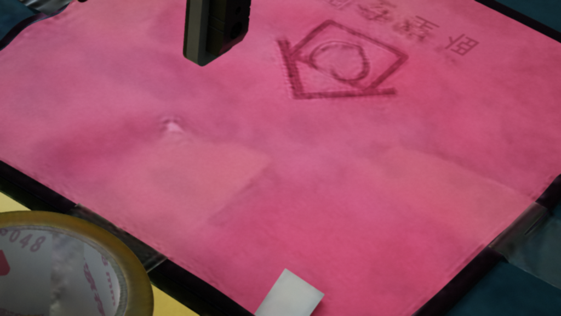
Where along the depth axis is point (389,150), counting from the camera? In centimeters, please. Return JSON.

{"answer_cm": 77.5}

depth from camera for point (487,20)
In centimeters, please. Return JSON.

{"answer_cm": 87.5}

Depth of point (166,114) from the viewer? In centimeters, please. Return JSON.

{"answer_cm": 78.4}

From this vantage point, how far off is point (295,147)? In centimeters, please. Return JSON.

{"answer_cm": 77.1}

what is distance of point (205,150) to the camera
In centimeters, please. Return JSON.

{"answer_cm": 76.4}

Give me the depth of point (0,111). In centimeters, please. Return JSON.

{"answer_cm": 77.5}

